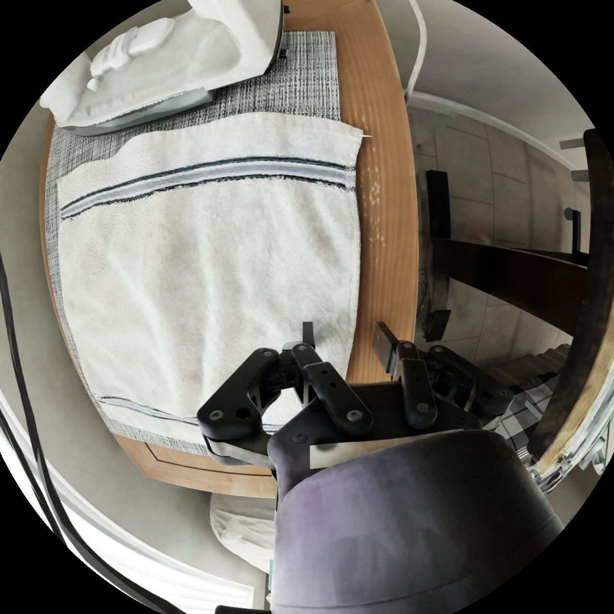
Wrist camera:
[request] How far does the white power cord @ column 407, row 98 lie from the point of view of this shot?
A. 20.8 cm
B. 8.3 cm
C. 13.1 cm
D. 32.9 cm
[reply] C
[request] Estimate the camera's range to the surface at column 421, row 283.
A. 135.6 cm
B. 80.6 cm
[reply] B
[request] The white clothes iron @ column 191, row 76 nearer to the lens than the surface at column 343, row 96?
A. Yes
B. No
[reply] A
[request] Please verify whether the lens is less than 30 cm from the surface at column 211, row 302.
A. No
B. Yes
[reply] B
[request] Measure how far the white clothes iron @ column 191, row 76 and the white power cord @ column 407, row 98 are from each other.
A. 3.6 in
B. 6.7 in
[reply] B
